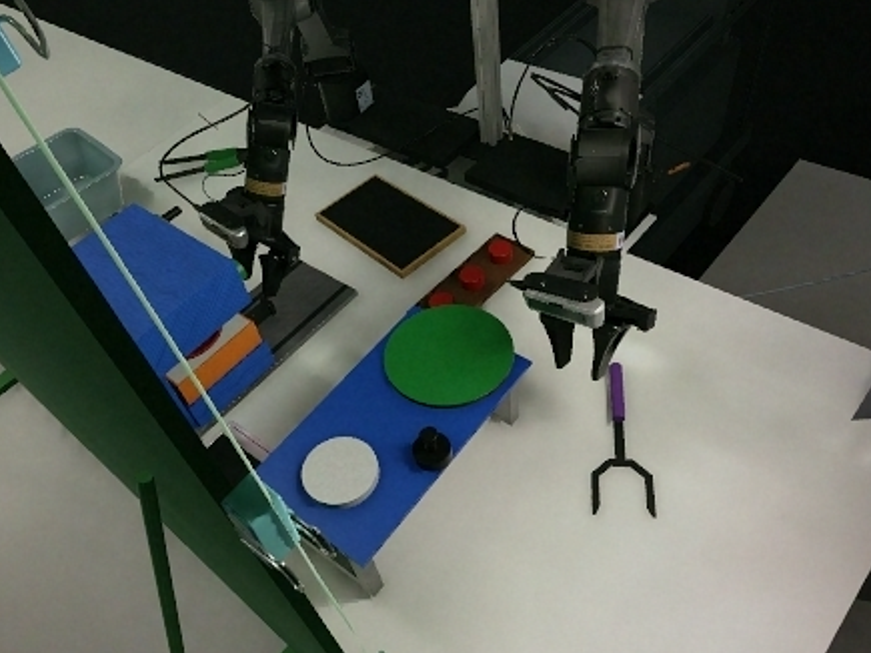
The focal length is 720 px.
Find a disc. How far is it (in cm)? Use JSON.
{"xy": [467, 353], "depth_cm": 85.7}
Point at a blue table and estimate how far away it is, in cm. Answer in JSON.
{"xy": [363, 445], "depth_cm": 79.6}
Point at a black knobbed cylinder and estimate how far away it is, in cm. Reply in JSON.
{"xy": [427, 443], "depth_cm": 75.0}
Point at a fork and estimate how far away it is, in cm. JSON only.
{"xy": [631, 463], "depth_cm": 86.7}
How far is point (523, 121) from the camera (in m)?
1.357
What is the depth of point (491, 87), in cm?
122.1
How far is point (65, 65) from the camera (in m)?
1.828
